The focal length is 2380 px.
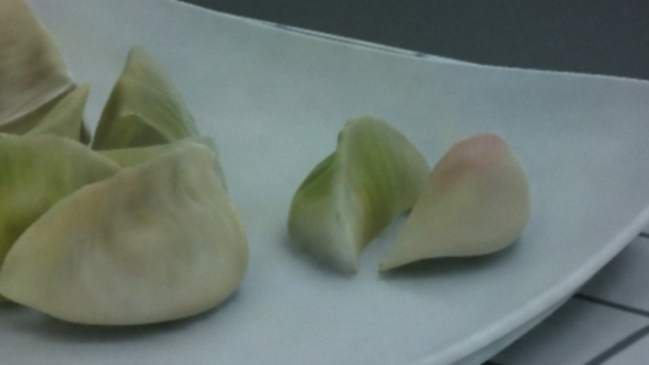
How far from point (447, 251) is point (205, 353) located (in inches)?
2.34

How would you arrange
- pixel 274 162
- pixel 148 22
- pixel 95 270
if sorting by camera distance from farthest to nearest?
1. pixel 148 22
2. pixel 274 162
3. pixel 95 270

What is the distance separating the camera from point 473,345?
41.2cm

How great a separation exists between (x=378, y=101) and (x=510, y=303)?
0.119 meters

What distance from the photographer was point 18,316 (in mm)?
453

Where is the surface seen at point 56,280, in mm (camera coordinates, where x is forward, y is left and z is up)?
(443, 50, -18)

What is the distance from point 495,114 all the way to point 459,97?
0.041ft

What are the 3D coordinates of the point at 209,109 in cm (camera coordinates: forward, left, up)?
(57.8, 2.8, 1.8)

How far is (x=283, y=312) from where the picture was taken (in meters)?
0.456

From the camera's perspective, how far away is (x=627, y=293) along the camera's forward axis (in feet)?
1.589

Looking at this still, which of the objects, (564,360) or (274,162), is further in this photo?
(274,162)

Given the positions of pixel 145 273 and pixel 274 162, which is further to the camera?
pixel 274 162

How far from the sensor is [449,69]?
561 millimetres

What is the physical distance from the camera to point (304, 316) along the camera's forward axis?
455 mm

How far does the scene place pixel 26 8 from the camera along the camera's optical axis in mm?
558

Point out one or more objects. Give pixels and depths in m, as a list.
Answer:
- green dumpling [348,191]: 0.476 m
- pinkish beige dumpling [472,206]: 0.469 m

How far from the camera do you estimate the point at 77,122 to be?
51.1 centimetres

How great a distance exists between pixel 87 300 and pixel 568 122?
0.460ft
